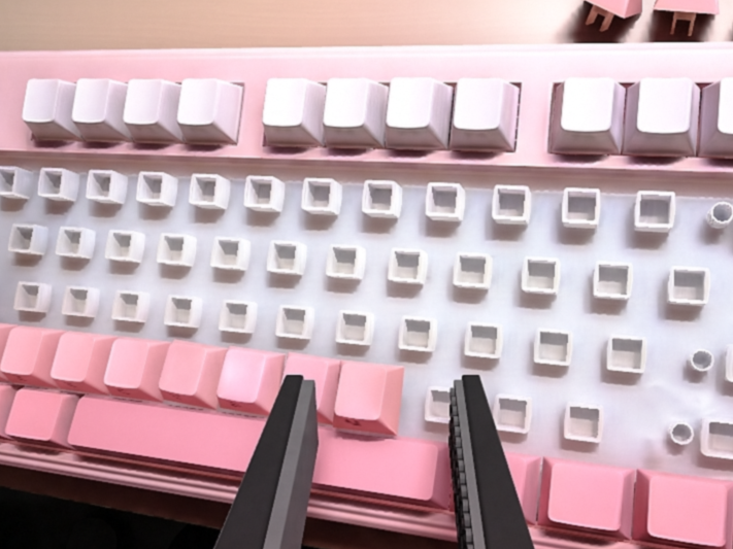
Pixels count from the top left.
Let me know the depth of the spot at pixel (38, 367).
232 mm
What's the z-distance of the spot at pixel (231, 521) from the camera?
137 mm
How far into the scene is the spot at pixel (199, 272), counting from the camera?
234 mm
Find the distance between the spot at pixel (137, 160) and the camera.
246 mm
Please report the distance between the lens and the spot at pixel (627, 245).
195 mm
